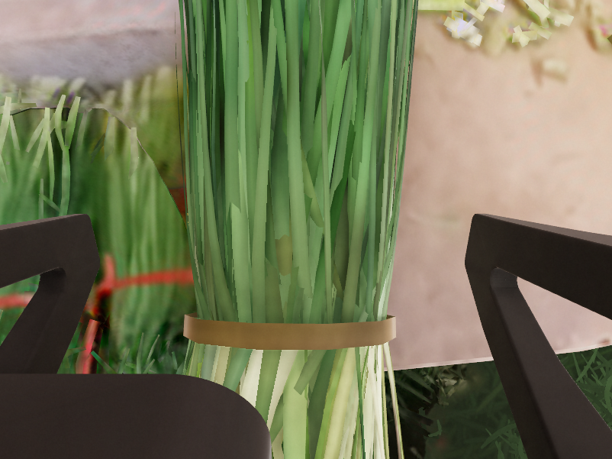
(1) camera distance: point column 34, row 34 less than point column 149, row 313? Return a boolean.
Solution: true
(2) hey which is further back, point column 24, row 353 or point column 307, row 23
Tell me briefly.
Solution: It would be point column 307, row 23.
(3) Determine whether point column 16, row 264 is located at a distance greater than 5 cm from the camera. Return a boolean.
Solution: true
(4) How far into the scene is point column 529, row 124, counting from the camera in cm? Tell me briefly.
Solution: Around 18.4 cm.
(5) Can you measure point column 529, row 124 to point column 307, row 23 in cm? Tell me briefly.
Solution: It comes to 10.5 cm.
(6) Would point column 104, row 39 be more than 10 cm from the camera in this shot? Return a boolean.
Solution: true
